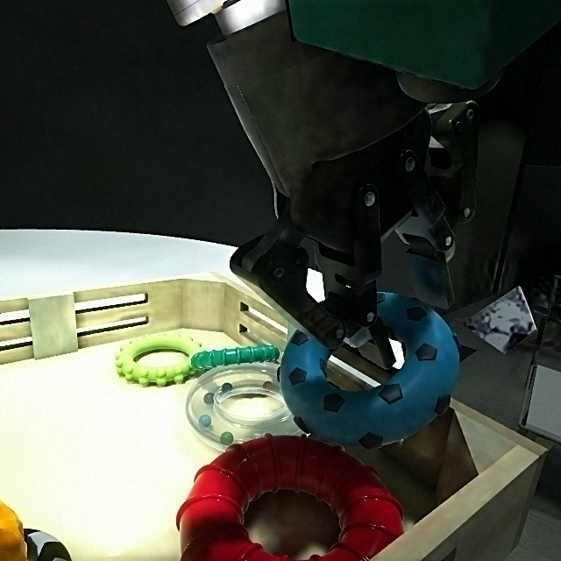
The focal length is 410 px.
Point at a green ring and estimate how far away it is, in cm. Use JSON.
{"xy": [234, 356], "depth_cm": 26.3}
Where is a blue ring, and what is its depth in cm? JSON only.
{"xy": [392, 420], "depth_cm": 18.0}
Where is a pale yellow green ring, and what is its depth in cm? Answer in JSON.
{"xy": [176, 374], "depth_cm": 28.7}
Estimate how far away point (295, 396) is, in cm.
20.6
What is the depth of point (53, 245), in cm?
66.8
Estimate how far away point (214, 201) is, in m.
1.56
